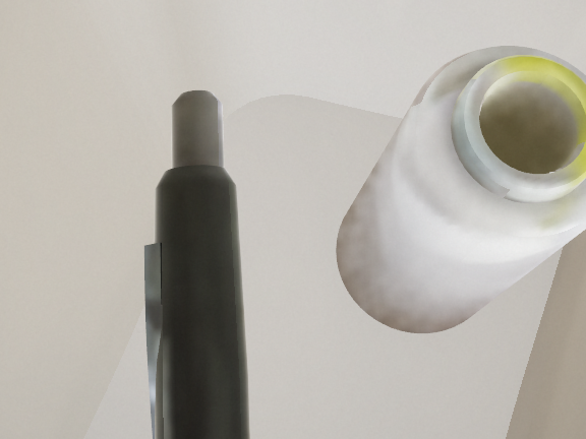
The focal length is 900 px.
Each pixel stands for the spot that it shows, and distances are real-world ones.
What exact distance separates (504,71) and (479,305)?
80 mm

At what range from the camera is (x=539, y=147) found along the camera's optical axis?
18.1 centimetres

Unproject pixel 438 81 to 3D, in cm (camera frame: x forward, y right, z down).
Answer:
(16.5, 2.6, -2.5)

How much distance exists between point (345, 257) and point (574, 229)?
0.301 ft

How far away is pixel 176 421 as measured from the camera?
0.362ft

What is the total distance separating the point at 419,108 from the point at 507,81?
0.02 metres

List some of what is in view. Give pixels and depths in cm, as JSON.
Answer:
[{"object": "black pen", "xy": [206, 390], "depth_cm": 11.0}, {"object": "white thread spool", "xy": [423, 240], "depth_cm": 17.8}]

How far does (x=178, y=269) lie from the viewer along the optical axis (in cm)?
11.4

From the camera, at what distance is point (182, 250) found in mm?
114

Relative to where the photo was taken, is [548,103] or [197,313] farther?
[548,103]

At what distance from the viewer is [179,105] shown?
4.74 inches

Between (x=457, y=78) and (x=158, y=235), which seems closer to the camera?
(x=158, y=235)

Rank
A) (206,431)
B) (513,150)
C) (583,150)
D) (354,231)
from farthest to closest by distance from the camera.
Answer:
(354,231) > (513,150) > (583,150) > (206,431)

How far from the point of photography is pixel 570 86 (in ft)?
0.52

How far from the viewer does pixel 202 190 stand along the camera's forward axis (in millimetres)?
115

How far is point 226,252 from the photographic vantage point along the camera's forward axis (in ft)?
0.38

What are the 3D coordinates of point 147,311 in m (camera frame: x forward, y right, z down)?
(0.116, -0.019, 0.012)

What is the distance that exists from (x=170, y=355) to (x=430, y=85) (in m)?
0.08
